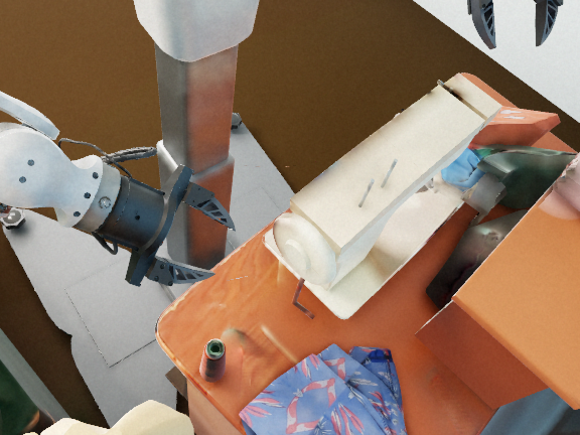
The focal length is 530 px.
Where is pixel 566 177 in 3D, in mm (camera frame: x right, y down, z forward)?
(391, -56, 753)

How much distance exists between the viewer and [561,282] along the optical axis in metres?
0.711

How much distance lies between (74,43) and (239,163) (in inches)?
31.87

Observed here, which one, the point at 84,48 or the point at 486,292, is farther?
the point at 84,48

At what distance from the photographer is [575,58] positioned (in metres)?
2.040

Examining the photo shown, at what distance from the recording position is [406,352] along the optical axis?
2.728ft

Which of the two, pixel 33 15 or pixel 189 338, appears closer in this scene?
pixel 189 338

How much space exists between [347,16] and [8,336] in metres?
1.766

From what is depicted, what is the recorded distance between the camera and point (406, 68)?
7.149 ft

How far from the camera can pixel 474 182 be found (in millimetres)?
926

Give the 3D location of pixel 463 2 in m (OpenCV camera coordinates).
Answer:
(0.729, -0.902, 2.238)

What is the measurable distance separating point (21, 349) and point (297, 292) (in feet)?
3.319

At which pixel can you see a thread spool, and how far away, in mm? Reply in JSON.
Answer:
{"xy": [211, 366], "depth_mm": 694}

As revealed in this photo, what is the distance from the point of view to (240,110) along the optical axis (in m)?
1.938

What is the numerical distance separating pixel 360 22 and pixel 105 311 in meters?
1.586

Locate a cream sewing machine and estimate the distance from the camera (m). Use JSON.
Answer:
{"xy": [375, 235], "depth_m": 0.742}

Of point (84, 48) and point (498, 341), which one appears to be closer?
point (498, 341)

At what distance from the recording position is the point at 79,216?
540 millimetres

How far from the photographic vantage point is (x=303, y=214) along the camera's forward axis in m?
0.633
